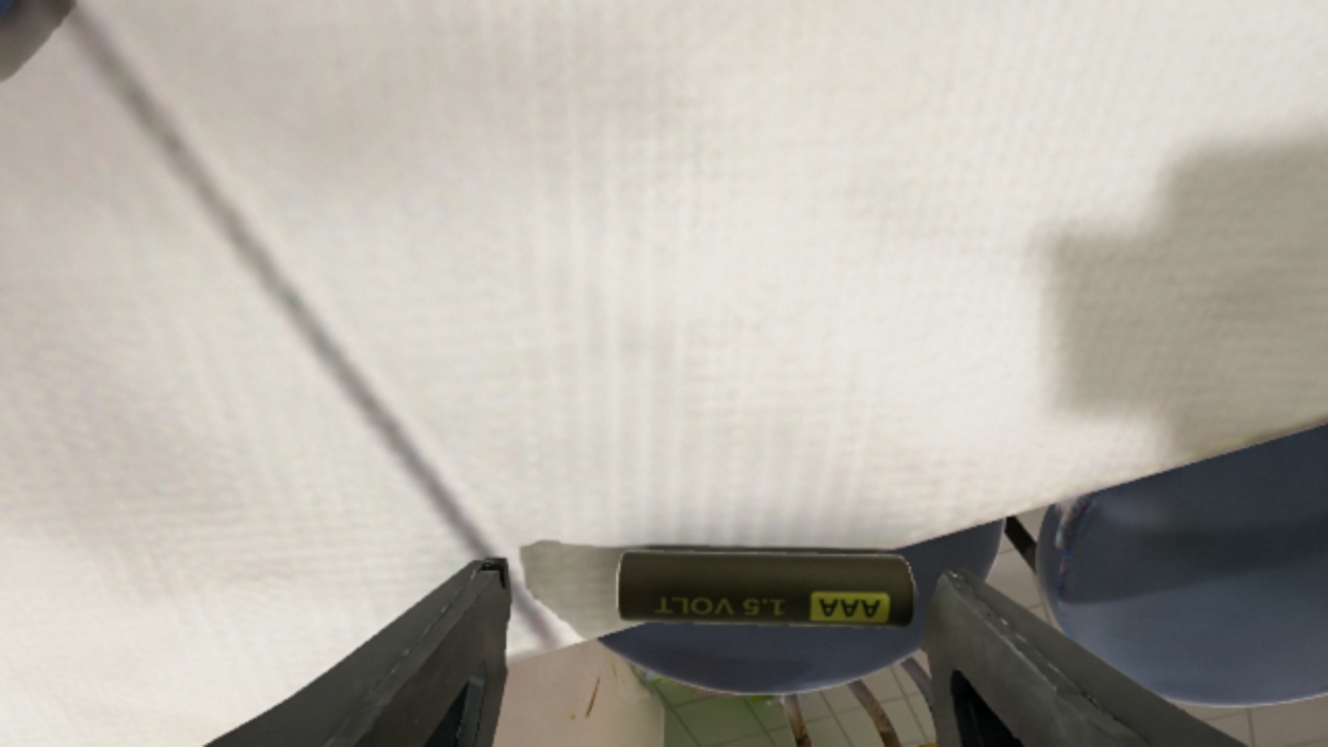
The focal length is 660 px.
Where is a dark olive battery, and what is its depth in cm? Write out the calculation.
Location: (791, 596)
Endpoints: (616, 586), (916, 591)
Span in pixels = √((916 - 616)² + (591 - 586)²) = 300 px
True span ≈ 4.3 cm
Depth = focal length × true span / span in pixels = 660 × 4.3 / 300 = 9.5 cm
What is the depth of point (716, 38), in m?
0.070
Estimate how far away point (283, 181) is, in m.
0.079
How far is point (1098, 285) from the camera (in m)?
0.081
